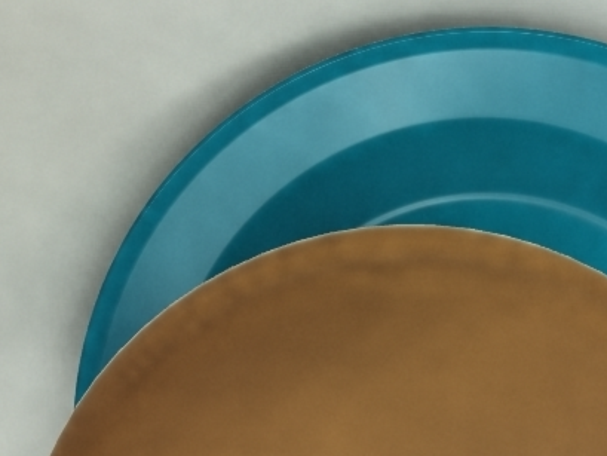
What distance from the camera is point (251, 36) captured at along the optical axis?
0.165 meters

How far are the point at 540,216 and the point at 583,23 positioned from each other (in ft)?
0.080

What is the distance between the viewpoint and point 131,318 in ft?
0.519

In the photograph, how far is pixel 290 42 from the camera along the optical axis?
6.46 inches

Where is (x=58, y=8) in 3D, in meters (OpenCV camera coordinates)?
(-0.030, -0.027, 0.167)

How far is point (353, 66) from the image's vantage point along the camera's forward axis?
0.502 ft

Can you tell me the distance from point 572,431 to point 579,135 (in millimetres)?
61

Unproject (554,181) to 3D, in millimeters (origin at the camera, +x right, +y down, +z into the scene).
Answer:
(31, -6, 157)

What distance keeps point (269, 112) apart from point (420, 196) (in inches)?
0.84

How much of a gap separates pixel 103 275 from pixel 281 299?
7.1 cm

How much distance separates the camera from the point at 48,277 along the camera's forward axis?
6.65 inches

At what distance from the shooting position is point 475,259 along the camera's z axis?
10.1 centimetres

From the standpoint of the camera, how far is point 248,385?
102 mm

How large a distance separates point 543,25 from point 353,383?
7.5 centimetres

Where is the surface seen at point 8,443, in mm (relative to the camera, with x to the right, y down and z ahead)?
(-38, 28, 171)

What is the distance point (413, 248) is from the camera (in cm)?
10.1

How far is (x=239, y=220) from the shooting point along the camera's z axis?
158mm
